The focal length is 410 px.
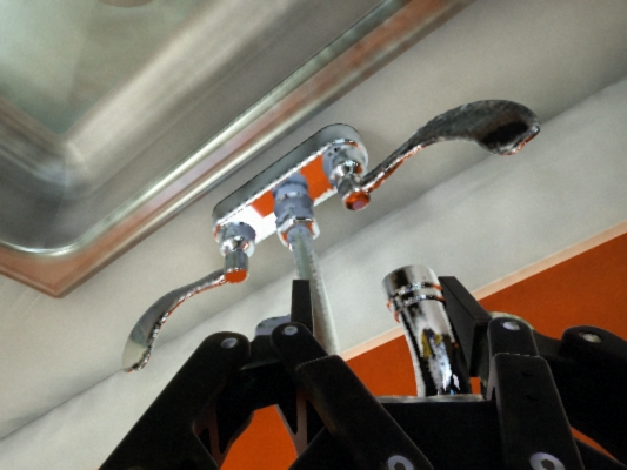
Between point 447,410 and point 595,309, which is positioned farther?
point 595,309

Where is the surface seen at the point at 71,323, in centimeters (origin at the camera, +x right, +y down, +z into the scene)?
(-24.7, 9.0, 40.3)

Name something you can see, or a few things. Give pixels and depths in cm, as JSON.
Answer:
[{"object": "faucet handle", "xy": [149, 321], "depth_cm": 29.9}, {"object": "faucet spout", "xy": [424, 308], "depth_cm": 13.7}]

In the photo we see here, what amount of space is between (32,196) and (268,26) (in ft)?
0.860

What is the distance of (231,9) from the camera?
12.79 inches

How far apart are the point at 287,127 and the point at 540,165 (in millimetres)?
188

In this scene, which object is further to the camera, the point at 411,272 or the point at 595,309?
the point at 595,309

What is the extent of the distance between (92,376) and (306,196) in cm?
37.2

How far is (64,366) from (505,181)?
0.491 meters

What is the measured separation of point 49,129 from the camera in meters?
0.369

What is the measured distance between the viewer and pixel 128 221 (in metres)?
0.322

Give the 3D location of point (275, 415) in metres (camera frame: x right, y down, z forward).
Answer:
(-0.032, 0.150, 0.339)

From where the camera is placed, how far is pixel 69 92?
0.350 meters

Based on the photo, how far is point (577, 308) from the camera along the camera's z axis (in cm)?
26.0

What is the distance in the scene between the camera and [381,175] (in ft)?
0.823

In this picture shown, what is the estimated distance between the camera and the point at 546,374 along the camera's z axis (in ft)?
0.315

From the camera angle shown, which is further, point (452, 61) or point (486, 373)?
point (452, 61)

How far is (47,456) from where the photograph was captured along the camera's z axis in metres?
0.470
